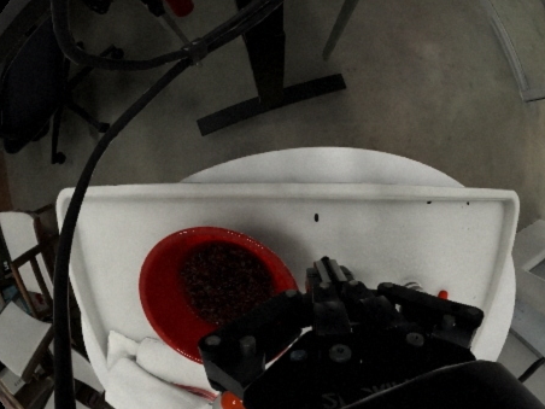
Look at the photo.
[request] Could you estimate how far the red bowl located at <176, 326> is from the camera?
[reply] around 226 mm
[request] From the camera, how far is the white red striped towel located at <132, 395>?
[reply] around 248 mm
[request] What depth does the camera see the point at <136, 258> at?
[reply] around 254 mm
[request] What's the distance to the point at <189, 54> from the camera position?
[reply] around 98 mm
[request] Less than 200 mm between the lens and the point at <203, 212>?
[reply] no
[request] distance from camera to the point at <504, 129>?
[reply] around 872 mm
